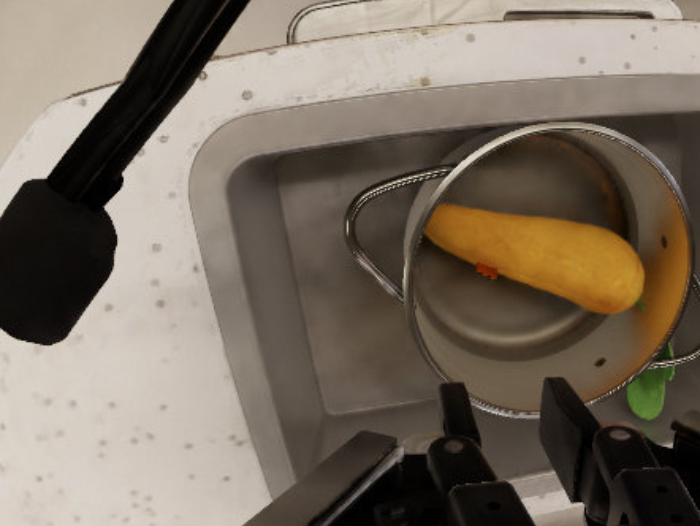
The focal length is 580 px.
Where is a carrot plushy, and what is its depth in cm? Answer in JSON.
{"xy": [545, 252], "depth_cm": 25.3}
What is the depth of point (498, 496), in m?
0.099
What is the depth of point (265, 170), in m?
0.243
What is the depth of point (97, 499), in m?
0.239
